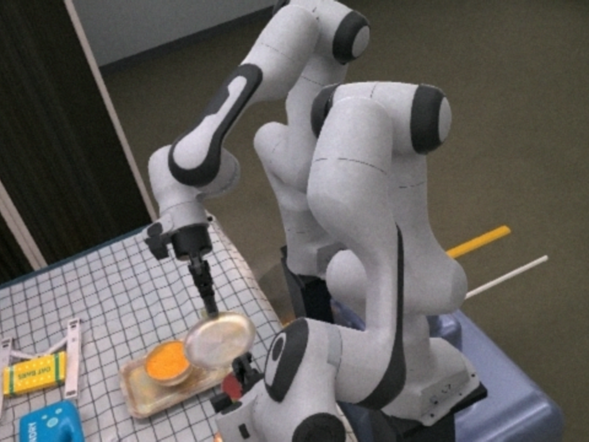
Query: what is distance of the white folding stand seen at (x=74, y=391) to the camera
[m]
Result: Approx. 1.59 metres
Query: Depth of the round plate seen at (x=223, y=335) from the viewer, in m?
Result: Approx. 1.24 metres
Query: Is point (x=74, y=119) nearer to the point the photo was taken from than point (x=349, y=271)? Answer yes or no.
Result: No
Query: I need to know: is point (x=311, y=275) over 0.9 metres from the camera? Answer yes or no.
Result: Yes
